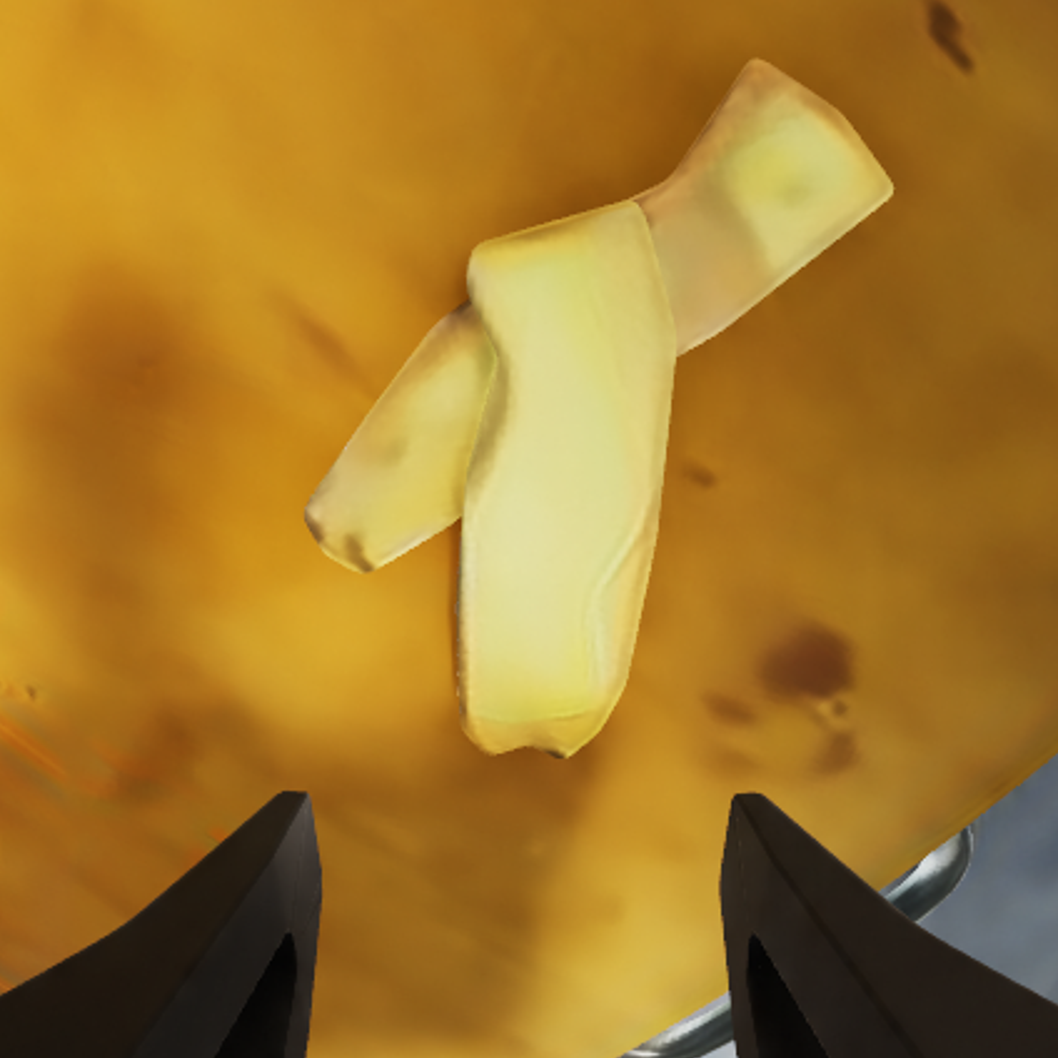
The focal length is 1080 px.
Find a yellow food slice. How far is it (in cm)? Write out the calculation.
Pixel: (605, 353)
Opposite edges: (466, 475), (663, 481)
Size in the image = √((663 - 466)² + (481 - 475)²) = 197 px
Actual size ≈ 2.3 cm
Distance = focal length · actual size / size in the image = 1080 · 2.3 / 197 = 12.6 cm
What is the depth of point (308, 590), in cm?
13.4
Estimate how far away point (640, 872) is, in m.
0.15
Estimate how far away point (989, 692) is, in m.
0.14
